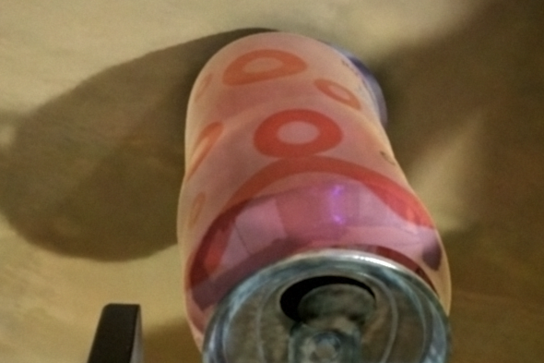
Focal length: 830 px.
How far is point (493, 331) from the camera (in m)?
0.33
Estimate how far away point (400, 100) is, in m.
0.28
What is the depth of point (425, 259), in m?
0.18
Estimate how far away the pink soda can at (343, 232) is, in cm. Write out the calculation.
Actual span ~ 5.8 cm
Opposite edges: (179, 249), (434, 224)
Apparent span = sqrt((434 - 179)**2 + (249 - 224)**2) = 256 px
Depth = focal length * actual span / apparent span = 830 * 5.8 / 256 = 18.8 cm
